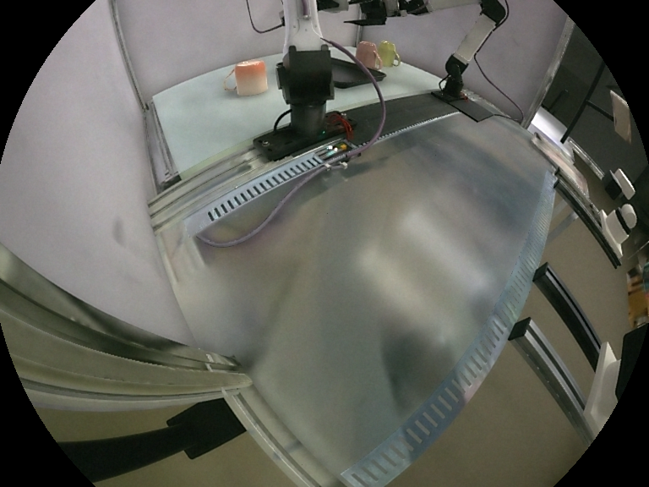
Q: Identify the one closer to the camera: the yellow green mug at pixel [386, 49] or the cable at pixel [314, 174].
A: The cable
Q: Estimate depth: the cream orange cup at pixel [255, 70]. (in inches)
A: ~18.0 inches
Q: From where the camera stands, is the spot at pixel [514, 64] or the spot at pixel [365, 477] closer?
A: The spot at pixel [365, 477]
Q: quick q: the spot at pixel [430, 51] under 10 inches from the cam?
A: No
